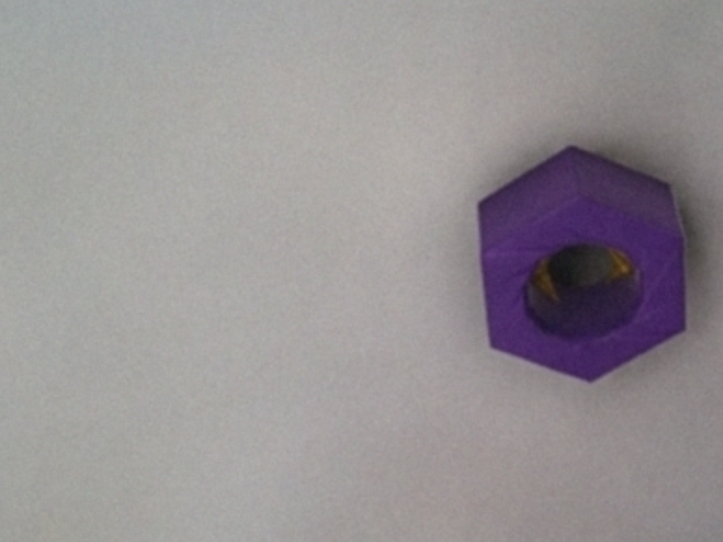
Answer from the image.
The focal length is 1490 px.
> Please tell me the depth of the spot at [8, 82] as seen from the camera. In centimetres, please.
around 16.3 cm
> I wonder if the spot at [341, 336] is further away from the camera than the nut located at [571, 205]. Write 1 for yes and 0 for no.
1
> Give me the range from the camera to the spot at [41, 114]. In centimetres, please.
around 16.5 cm
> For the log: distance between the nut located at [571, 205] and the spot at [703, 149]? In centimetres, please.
around 1.9 cm
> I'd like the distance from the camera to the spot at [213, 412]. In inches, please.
around 7.4 in
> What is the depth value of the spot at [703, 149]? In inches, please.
around 6.4 in
